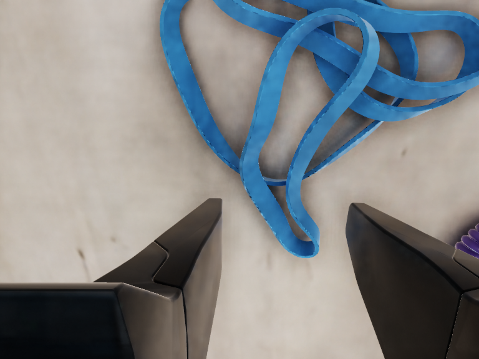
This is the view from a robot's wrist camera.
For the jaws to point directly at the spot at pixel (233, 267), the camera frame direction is down.
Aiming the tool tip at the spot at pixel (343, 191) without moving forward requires 2.0 centimetres to the right and 0.4 centimetres up.
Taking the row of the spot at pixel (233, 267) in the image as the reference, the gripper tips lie above it.
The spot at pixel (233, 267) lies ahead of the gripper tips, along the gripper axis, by 1.3 centimetres.
